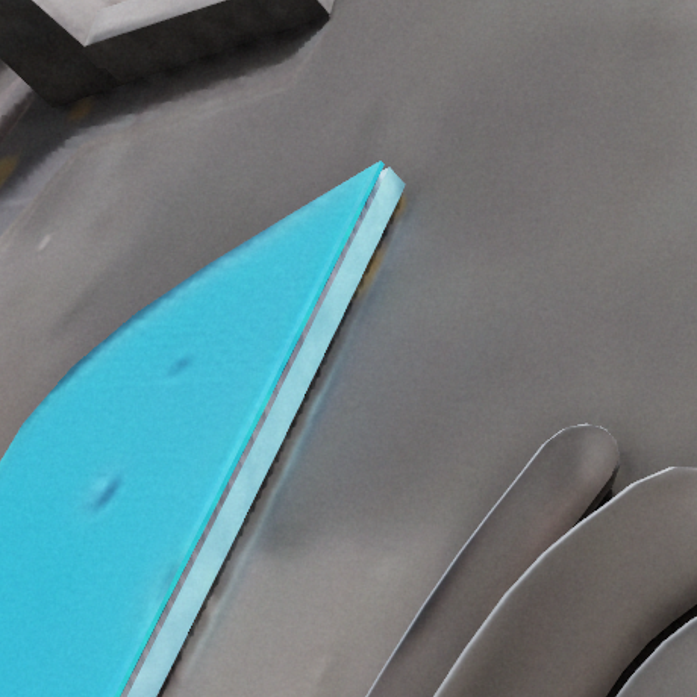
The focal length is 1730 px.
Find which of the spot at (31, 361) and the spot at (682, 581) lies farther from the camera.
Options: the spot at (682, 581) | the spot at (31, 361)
the spot at (31, 361)
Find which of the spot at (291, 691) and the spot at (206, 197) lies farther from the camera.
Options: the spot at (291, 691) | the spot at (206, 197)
the spot at (206, 197)
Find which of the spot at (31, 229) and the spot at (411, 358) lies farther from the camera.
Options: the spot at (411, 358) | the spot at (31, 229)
the spot at (31, 229)
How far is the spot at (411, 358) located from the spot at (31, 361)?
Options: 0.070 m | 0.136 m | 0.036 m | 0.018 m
0.136 m
